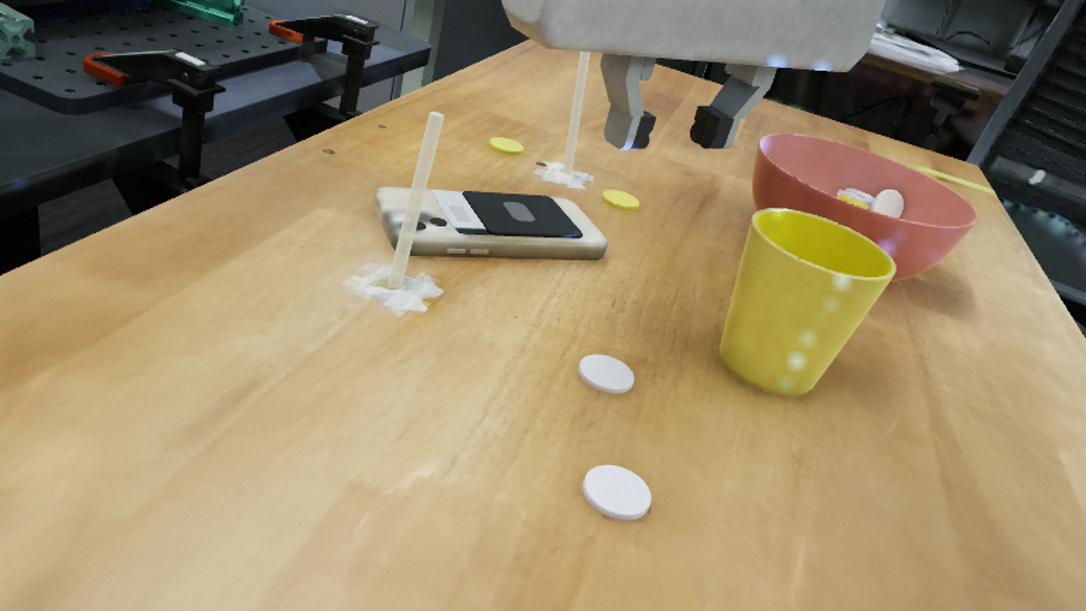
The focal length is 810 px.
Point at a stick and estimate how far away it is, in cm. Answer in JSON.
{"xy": [577, 112], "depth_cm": 63.5}
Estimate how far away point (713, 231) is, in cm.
63.2
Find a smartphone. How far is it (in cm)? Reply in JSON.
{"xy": [454, 215], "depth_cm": 50.9}
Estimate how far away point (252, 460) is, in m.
0.312
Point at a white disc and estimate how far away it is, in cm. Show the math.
Location: (608, 487)
Opposite edges: (585, 476), (648, 508)
Span in the image = √((648 - 585)² + (508 - 476)²) = 71 px
True span ≈ 2.9 cm
Depth = focal length · true span / span in the image = 810 · 2.9 / 71 = 33.1 cm
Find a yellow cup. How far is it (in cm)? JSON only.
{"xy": [813, 310], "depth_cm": 40.6}
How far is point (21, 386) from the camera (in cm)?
31.5
